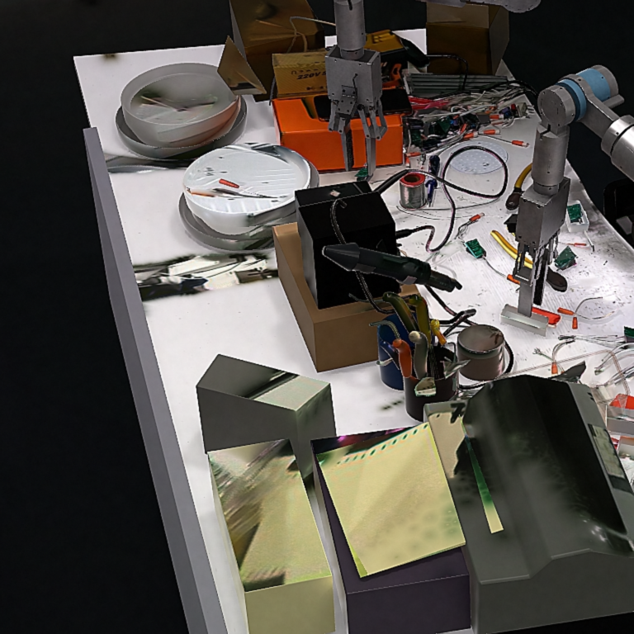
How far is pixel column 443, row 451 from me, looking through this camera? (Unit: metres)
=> About 2.61 metres
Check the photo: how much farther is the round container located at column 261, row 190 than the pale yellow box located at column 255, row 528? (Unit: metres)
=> About 0.67 metres
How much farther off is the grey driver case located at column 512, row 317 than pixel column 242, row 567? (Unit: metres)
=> About 0.54 metres
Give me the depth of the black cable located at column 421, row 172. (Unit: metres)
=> About 3.20 metres
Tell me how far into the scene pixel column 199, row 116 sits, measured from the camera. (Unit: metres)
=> About 3.46 metres
